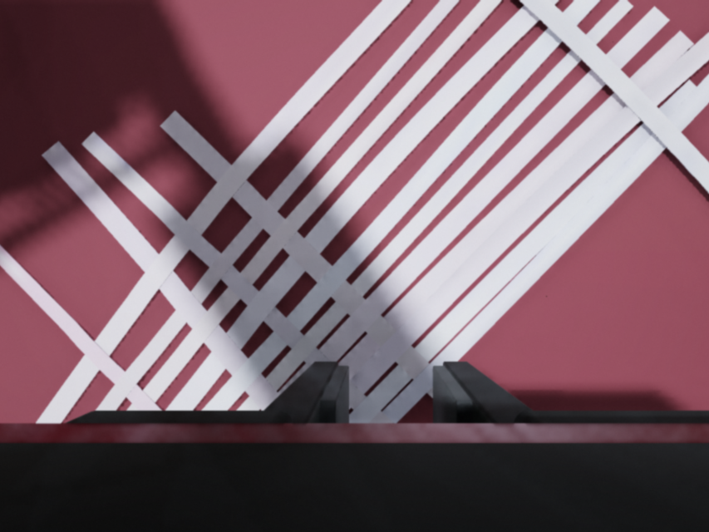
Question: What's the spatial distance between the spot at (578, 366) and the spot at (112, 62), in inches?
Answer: around 9.5 in

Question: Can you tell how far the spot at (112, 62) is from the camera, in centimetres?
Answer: around 19.6 cm

